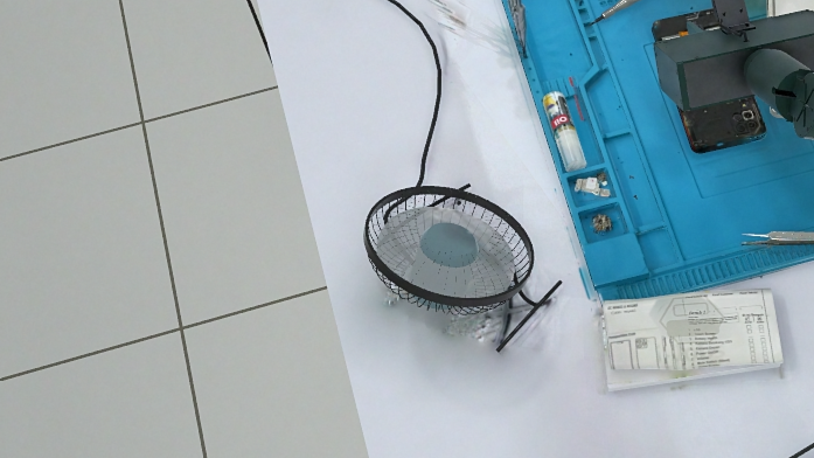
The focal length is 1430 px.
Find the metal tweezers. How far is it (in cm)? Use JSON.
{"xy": [787, 237], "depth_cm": 130.9}
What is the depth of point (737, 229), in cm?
133.2
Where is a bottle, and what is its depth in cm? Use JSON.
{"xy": [568, 145], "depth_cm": 136.2}
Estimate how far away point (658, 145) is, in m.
1.38
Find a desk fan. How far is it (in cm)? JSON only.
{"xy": [475, 272], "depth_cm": 124.9}
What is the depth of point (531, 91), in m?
1.41
